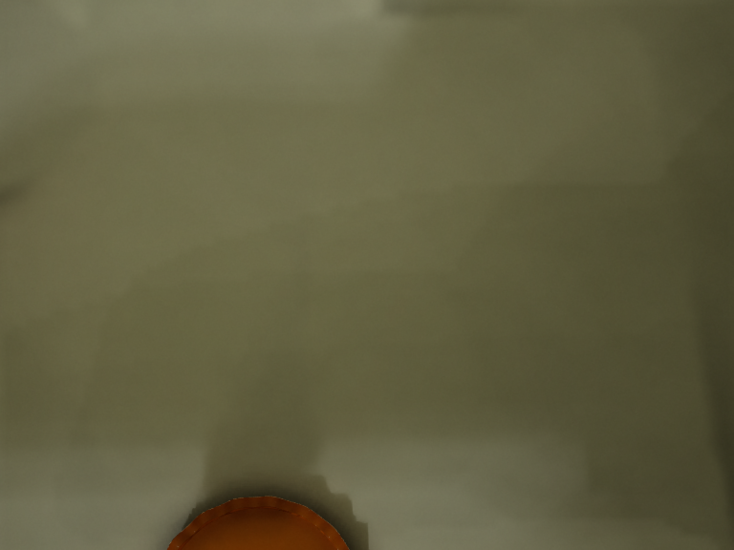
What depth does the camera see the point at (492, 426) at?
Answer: Approximately 14.8 cm.
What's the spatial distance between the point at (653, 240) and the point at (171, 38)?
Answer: Approximately 9.9 cm.
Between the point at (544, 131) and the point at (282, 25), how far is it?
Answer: Approximately 5.5 cm.
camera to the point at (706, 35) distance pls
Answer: Approximately 17.8 cm.
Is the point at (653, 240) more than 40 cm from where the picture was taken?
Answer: No.
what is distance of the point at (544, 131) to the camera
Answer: Approximately 16.8 cm.
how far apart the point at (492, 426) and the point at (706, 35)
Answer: Approximately 9.3 cm.
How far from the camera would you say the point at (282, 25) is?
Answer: Approximately 17.4 cm.
